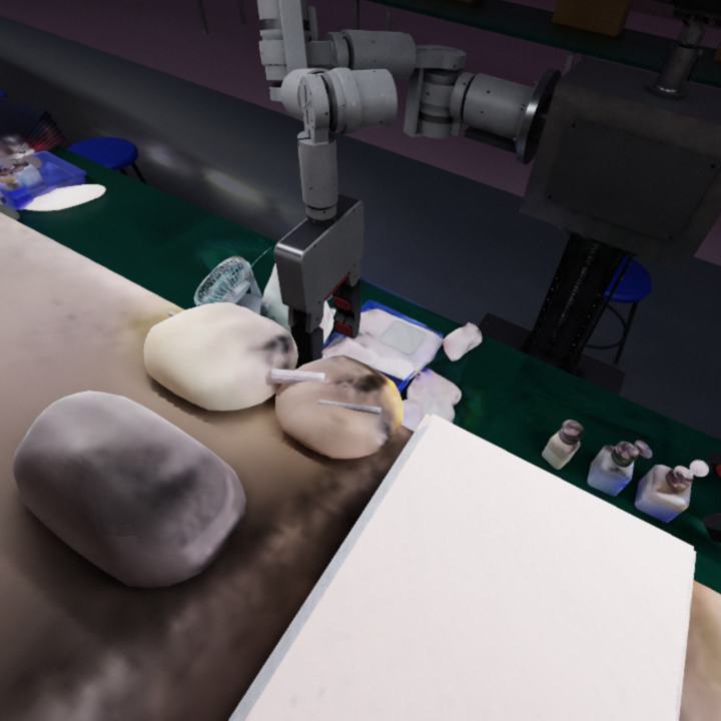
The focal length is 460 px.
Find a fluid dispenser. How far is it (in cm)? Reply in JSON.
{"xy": [657, 497], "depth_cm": 81.1}
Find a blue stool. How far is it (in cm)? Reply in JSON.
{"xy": [631, 291], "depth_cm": 176.9}
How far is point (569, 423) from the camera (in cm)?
85.7
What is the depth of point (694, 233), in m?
0.78
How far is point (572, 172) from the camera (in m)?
0.81
